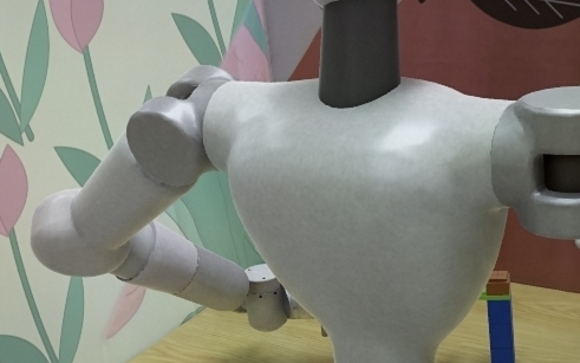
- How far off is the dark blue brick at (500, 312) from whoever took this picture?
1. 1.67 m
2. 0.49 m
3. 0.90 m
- 1. 1.67 m
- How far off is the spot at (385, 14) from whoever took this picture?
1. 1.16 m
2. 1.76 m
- 1. 1.16 m
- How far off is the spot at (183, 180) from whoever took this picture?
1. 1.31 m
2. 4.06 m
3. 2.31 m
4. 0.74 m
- 1. 1.31 m
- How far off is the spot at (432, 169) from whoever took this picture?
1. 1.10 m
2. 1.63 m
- 1. 1.10 m
